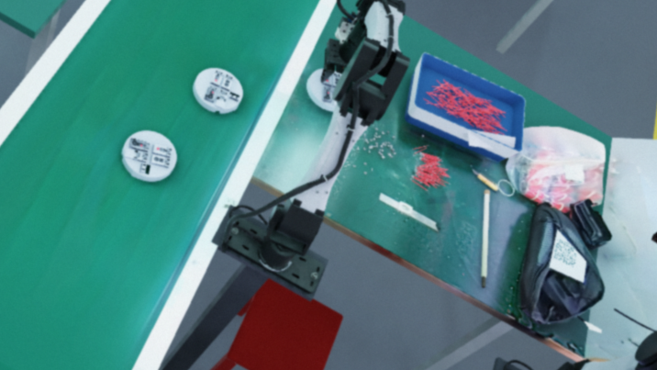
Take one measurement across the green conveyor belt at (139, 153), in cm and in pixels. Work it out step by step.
Physical size ≈ 40.3 cm
Edges: (37, 97), (220, 197)
Size in the image = sqrt((220 - 37)^2 + (197 - 97)^2) = 209 px
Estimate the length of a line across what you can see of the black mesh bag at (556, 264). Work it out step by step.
Physical size ≈ 15.4 cm
Edges: (524, 260), (599, 271)
Size in the image = sqrt((599 - 524)^2 + (271 - 260)^2) = 76 px
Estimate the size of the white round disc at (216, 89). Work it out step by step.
Physical size ≈ 10.5 cm
Edges: (195, 79), (240, 102)
Size in the image = sqrt((240 - 195)^2 + (102 - 79)^2) = 51 px
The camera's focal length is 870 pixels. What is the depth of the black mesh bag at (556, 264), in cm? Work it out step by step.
Depth = focal length * physical size / size in the image = 870 * 15.4 / 76 = 176.3 cm
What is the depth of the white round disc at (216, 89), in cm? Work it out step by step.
Depth = focal length * physical size / size in the image = 870 * 10.5 / 51 = 179.1 cm
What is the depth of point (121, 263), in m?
1.559
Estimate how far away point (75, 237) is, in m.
1.555
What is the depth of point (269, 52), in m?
1.959
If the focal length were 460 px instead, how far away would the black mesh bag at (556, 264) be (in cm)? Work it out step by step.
Depth = focal length * physical size / size in the image = 460 * 15.4 / 76 = 93.2 cm
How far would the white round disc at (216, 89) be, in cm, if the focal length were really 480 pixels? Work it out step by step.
Depth = focal length * physical size / size in the image = 480 * 10.5 / 51 = 98.8 cm
